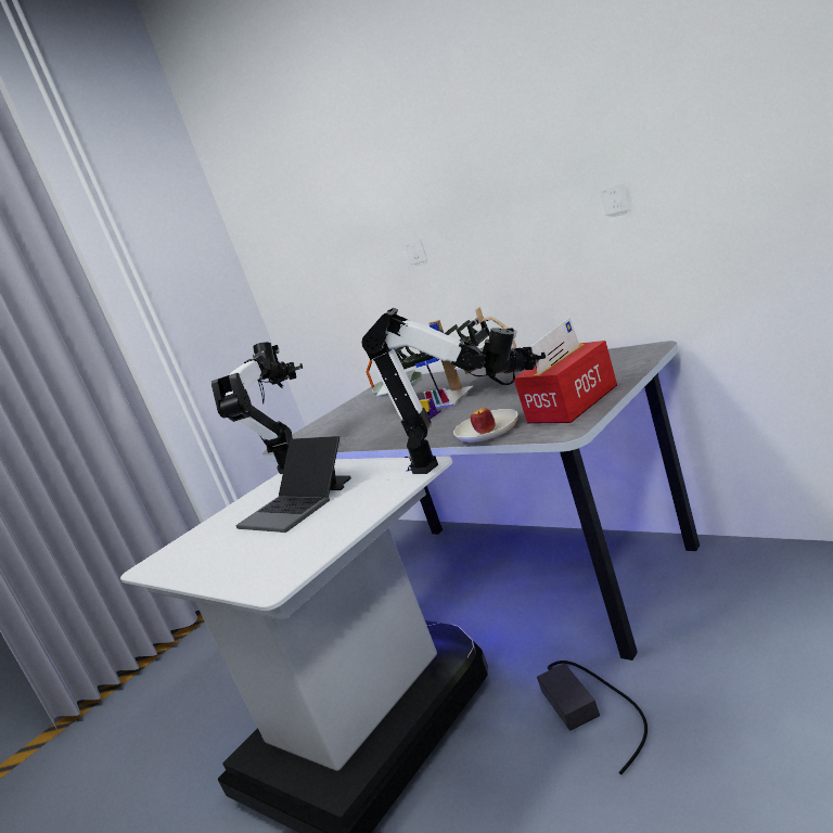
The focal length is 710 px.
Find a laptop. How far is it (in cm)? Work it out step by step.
Position in the image: (302, 498)
Endpoints: (270, 531), (331, 436)
Size in the image = √((331 - 270)² + (531 - 436)²) = 113 px
Physical size ≈ 32.5 cm
Depth = focal length × physical size / size in the image = 710 × 32.5 / 113 = 204.2 cm
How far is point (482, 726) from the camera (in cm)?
205.9
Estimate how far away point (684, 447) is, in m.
2.497
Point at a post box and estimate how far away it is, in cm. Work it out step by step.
Position in the image: (592, 383)
Endpoints: (522, 409), (611, 364)
Size in the image = √((611 - 522)² + (409 - 364)²) = 100 px
Physical size ≈ 29.9 cm
Depth = focal length × physical size / size in the image = 710 × 29.9 / 100 = 212.3 cm
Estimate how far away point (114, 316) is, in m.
3.028
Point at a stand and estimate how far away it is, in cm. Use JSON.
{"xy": [453, 382], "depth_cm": 260.3}
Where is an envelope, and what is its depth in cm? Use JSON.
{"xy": [559, 349], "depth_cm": 204.0}
